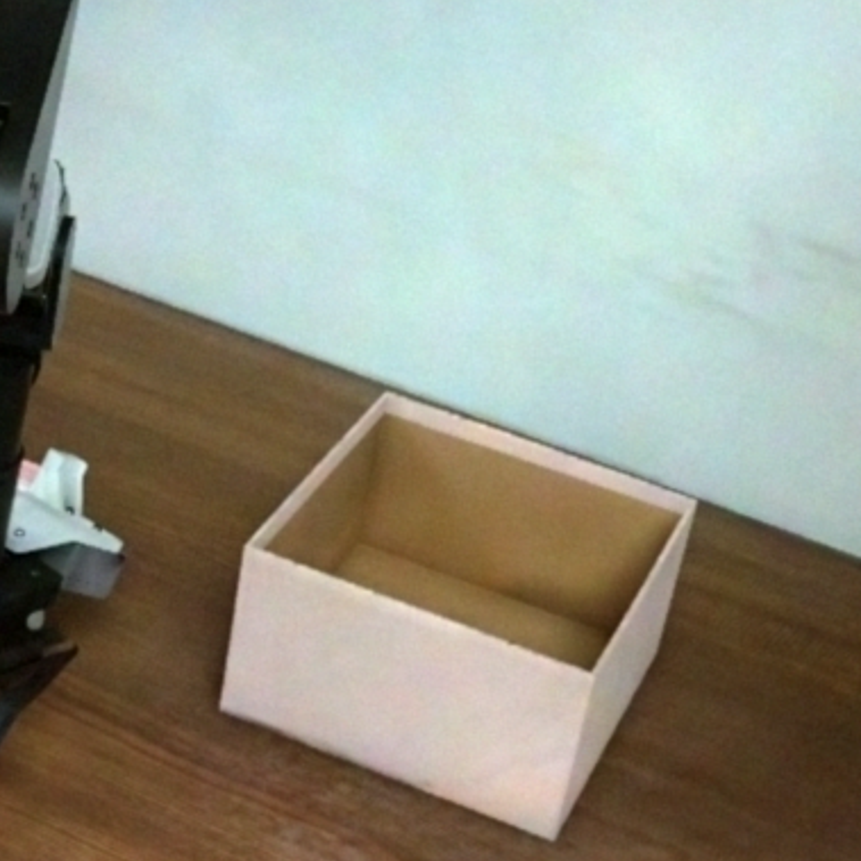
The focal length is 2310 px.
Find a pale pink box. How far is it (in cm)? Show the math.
Location: (535, 584)
Opposite edges: (261, 528), (642, 677)
Size in the image = sqrt((642 - 261)^2 + (677 - 528)^2) = 409 px
Actual size ≈ 21.7 cm
Distance = focal length * actual size / size in the image = 2310 * 21.7 / 409 = 122.6 cm
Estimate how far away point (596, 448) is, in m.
1.463
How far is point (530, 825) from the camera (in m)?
1.140
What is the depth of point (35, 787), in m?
1.111
